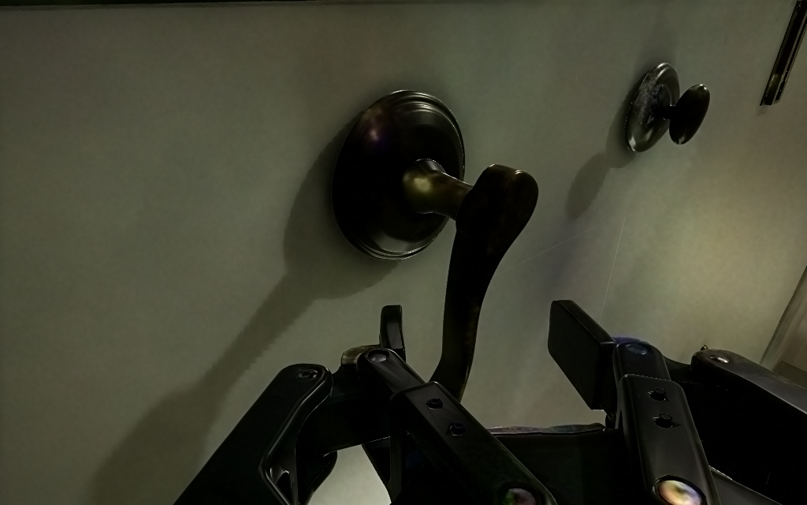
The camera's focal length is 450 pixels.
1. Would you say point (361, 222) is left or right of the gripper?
My answer: left.
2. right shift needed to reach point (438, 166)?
No
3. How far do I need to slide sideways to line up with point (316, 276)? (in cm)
6.2 centimeters left to line up with point (316, 276).
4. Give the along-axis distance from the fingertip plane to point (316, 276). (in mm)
14 millimeters or so.
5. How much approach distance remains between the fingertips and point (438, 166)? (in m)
Roughly 0.015 meters ahead of the tips.
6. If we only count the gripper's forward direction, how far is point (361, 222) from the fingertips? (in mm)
7 millimeters more.
